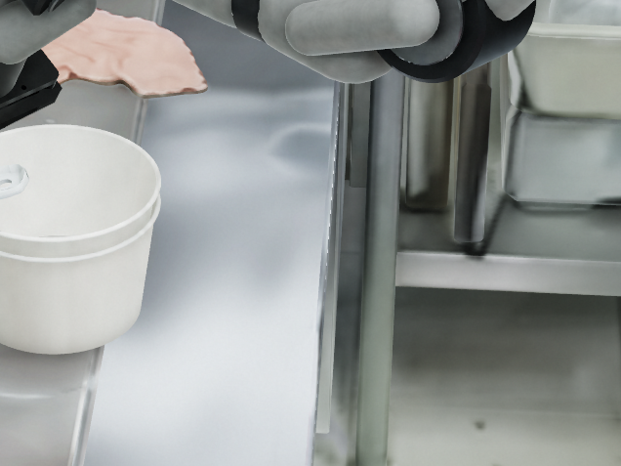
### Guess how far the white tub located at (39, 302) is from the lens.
~1.89 meters

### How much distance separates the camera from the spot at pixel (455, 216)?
~2.95 meters

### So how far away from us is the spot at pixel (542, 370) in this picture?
~3.29 meters

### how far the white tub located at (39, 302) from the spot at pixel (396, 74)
~1.00 meters

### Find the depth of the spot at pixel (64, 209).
~1.99 meters

